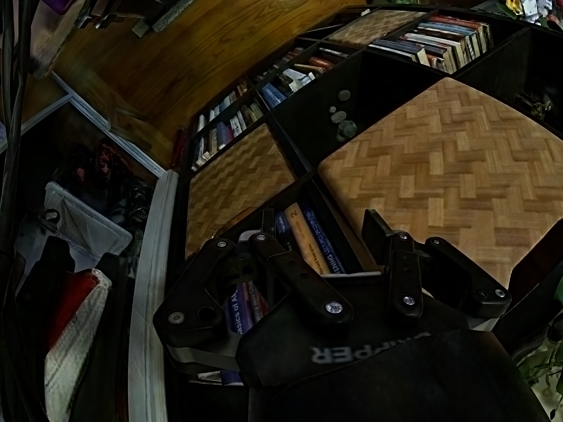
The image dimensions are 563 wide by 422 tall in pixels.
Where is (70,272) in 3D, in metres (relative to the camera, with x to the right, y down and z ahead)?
(-0.753, 0.220, 0.662)

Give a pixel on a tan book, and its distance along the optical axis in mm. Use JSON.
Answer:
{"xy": [301, 232], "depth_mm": 407}

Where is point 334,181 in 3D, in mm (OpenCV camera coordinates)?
(78, -43, 362)

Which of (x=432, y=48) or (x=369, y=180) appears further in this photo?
(x=432, y=48)

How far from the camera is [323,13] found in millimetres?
1079

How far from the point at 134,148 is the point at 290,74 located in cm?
105.4

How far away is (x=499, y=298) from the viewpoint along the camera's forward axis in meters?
0.071

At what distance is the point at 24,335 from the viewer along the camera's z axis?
41.6 centimetres

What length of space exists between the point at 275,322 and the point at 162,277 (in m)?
1.005

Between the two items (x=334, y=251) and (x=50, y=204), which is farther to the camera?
(x=50, y=204)

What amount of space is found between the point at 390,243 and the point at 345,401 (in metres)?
0.104

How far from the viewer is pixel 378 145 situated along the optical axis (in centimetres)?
34.8

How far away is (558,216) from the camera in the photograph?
0.144m

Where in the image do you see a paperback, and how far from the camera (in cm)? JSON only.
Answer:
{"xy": [469, 51], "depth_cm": 44.0}

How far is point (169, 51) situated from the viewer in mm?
1043

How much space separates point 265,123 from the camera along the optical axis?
0.694 metres

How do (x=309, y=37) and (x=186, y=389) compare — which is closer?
(x=186, y=389)

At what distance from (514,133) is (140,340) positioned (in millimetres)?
1068

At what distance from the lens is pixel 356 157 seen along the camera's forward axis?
36.2 cm
